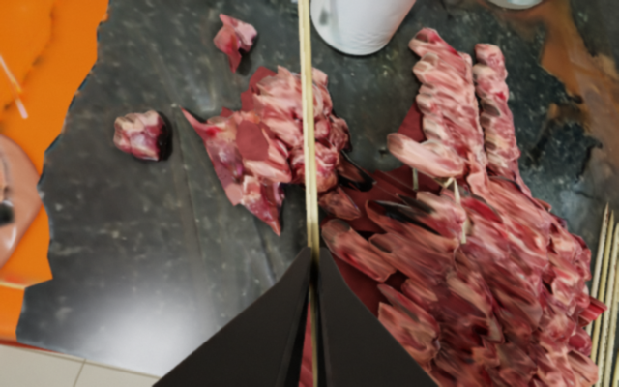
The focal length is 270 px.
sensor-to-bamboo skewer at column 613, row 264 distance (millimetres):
307
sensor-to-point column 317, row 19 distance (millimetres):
275
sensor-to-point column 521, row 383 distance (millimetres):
177
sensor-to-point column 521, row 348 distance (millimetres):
183
